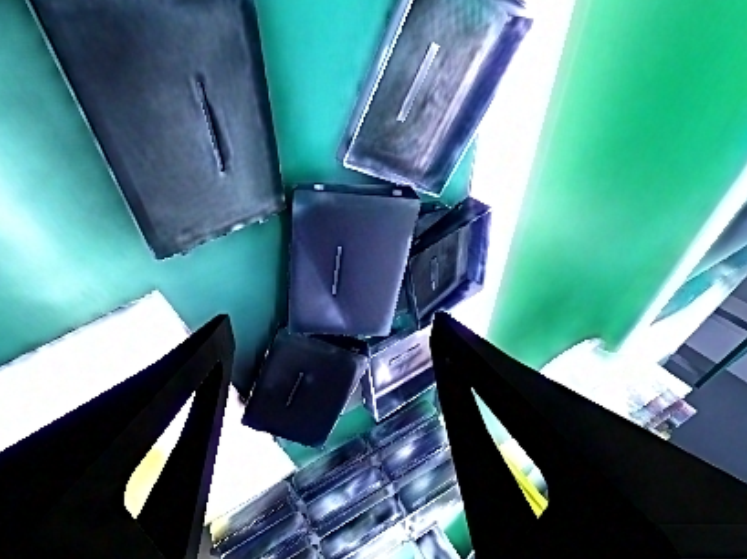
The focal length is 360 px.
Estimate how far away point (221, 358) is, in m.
0.106
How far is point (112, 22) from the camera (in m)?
0.090
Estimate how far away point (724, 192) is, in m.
0.413
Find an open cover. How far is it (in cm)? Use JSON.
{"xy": [417, 128], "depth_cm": 16.6}
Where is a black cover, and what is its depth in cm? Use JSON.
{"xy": [159, 99], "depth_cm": 10.5}
